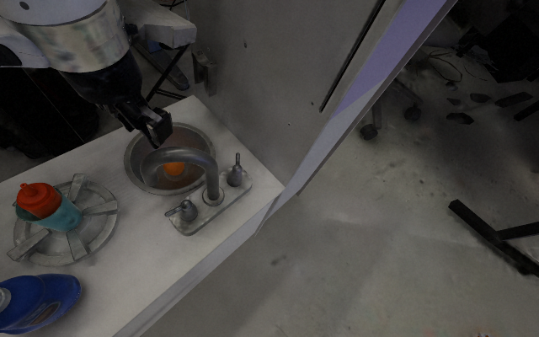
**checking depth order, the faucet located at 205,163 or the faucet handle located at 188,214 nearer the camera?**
faucet

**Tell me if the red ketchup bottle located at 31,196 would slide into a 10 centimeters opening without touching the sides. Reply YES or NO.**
YES.

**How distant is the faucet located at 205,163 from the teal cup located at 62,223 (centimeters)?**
22.0

